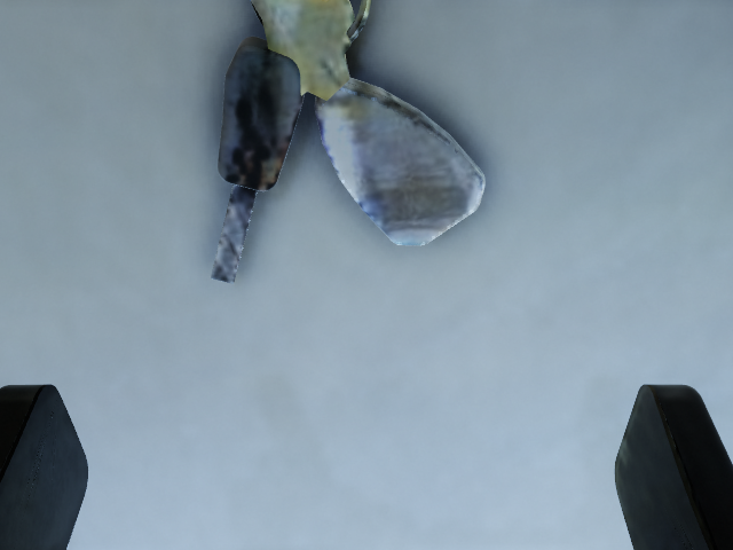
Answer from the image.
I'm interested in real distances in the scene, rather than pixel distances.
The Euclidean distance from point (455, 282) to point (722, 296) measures 6.5cm.
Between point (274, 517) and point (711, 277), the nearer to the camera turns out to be point (711, 277).
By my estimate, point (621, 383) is 19.1cm from the camera.
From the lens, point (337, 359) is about 18.7cm away.
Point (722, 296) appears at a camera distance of 17.3cm.
